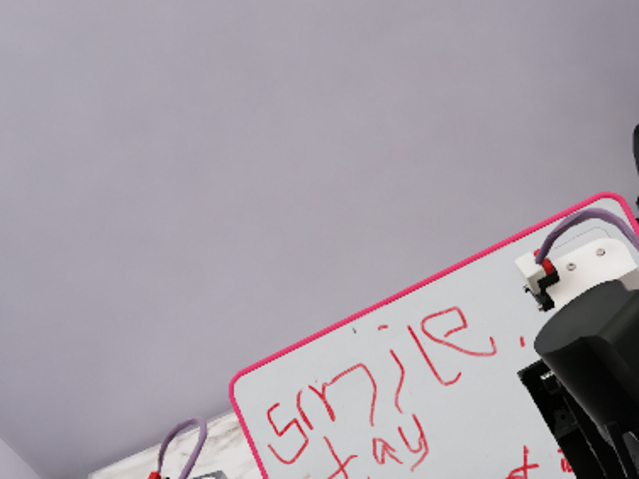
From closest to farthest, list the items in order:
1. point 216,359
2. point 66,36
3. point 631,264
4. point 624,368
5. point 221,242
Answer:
1. point 624,368
2. point 631,264
3. point 66,36
4. point 221,242
5. point 216,359

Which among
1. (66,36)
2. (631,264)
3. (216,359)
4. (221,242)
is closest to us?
(631,264)

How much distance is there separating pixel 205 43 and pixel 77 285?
35.0 cm

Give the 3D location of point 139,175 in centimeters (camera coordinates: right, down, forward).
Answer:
(-20.5, -7.3, 111.0)

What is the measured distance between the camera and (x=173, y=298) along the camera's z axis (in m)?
1.200

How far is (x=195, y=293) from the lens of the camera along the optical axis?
3.930 feet

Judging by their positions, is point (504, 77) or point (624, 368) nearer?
point (624, 368)

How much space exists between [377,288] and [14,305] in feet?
1.479

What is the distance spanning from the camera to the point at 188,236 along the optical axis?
1.155m

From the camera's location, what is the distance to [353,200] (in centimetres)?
114.3

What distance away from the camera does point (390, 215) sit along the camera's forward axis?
3.794 feet

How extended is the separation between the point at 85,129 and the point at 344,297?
14.76 inches

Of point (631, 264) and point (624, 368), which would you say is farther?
point (631, 264)

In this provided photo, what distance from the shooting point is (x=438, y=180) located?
3.723ft

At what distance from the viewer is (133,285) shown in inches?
46.71

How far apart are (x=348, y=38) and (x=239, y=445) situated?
20.92 inches

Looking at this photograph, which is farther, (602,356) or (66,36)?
(66,36)

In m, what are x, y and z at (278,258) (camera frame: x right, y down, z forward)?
(-0.050, 0.023, 1.178)

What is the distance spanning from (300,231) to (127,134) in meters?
0.231

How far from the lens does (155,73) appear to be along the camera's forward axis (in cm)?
104.8

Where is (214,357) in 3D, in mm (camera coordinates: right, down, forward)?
(-137, 154, 1250)

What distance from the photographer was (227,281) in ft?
3.909

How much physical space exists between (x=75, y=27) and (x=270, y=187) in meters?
0.275
